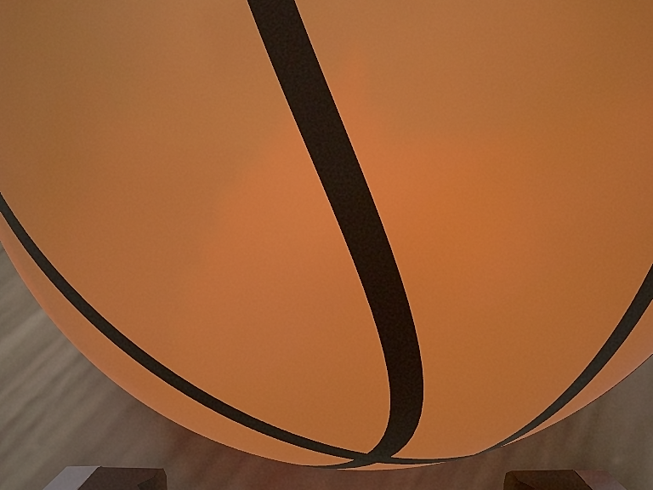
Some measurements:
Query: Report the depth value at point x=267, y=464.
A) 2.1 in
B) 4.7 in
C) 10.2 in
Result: B
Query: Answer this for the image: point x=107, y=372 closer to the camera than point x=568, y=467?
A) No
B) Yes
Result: B
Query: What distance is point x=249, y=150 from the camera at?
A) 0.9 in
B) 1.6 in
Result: B
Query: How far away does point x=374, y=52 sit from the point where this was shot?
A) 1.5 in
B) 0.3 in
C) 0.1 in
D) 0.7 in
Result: A
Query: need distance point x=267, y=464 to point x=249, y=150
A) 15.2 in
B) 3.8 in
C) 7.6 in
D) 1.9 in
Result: B
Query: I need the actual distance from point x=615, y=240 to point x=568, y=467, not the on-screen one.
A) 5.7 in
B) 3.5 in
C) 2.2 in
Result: B
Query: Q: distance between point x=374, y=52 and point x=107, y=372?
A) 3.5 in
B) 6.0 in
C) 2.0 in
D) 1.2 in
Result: C
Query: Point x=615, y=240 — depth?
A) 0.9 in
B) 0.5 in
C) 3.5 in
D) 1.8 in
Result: D
